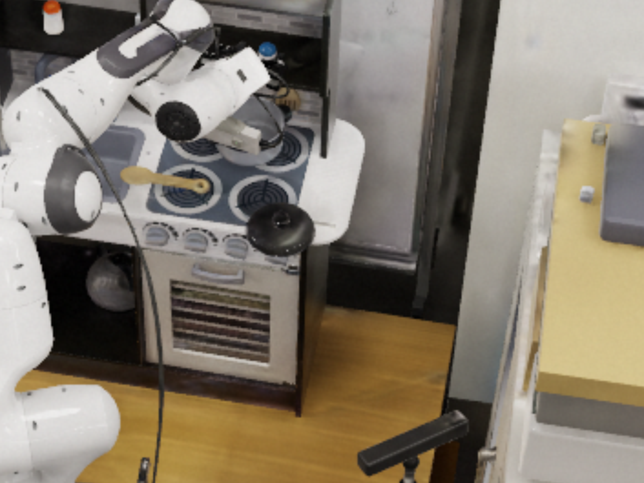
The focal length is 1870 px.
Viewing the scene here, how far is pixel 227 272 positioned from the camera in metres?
3.321

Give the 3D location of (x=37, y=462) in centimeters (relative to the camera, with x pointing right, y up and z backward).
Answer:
(-38.8, -30.1, -254.7)

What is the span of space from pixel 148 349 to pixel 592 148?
1155mm

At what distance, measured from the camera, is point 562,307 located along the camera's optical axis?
2490 mm

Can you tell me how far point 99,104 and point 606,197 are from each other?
0.719 m

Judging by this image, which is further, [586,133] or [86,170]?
[586,133]

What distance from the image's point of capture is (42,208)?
98.63 inches

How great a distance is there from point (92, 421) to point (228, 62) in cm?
65.5

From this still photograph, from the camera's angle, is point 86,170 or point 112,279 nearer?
point 86,170

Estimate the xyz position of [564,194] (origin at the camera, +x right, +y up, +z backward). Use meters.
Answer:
(0.339, 0.066, -2.625)

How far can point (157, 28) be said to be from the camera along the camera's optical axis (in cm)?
274.7

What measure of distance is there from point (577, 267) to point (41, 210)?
72.7 centimetres

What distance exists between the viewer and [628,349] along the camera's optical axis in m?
2.447

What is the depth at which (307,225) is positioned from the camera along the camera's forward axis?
319.1 centimetres

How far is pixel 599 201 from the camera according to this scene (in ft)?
8.591

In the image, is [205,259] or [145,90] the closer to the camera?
[145,90]

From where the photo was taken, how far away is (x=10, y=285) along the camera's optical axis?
8.122 feet
